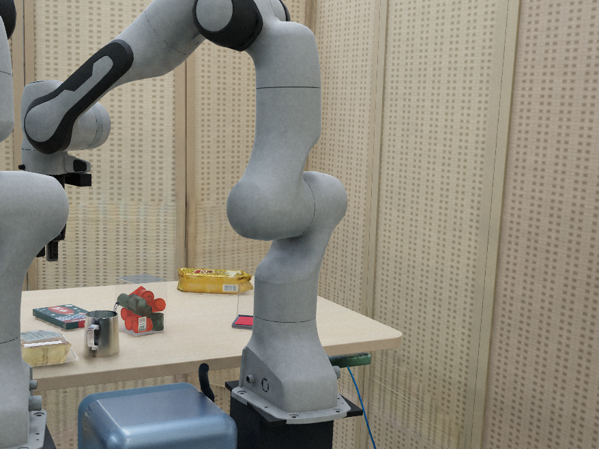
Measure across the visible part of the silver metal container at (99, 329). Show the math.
Actual size ≈ 6.5 cm
Endpoints: (84, 329), (118, 329)
Size in pixels = 118 - 84 = 34 px
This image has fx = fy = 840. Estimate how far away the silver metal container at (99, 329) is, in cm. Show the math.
Distance = focal length × actual size / size in pixels = 840 × 6.5 / 34 = 160.6 cm
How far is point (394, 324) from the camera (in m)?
2.524
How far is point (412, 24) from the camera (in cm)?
237.2
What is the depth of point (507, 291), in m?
2.086
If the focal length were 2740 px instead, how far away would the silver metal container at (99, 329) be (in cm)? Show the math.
Distance = focal length × actual size / size in pixels = 2740 × 6.5 / 34 = 523.8 cm
